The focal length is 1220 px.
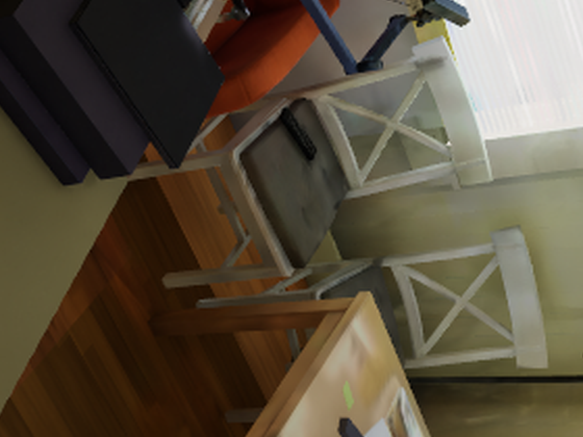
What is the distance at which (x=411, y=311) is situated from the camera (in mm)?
3944

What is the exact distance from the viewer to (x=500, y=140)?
12.204 feet

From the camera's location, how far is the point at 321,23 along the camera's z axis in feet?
8.258

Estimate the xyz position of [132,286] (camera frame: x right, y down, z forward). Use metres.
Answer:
(-0.471, 0.200, 3.590)

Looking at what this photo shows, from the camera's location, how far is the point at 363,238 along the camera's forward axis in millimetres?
4186

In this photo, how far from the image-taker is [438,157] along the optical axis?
12.616 ft

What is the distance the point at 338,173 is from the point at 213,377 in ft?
2.545

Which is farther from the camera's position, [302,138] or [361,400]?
[302,138]

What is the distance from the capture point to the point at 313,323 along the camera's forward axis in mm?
3338

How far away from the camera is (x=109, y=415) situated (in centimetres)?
345.1

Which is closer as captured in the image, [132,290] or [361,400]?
[361,400]

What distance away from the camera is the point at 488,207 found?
153.48 inches

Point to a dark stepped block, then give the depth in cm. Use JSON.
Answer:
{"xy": [40, 125], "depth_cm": 217.4}

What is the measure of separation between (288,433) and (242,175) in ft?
2.534

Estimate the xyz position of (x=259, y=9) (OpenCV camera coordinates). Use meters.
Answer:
(-0.092, -0.581, 3.453)

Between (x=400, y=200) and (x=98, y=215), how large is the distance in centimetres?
182.1

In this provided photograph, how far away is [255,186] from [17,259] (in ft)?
4.104
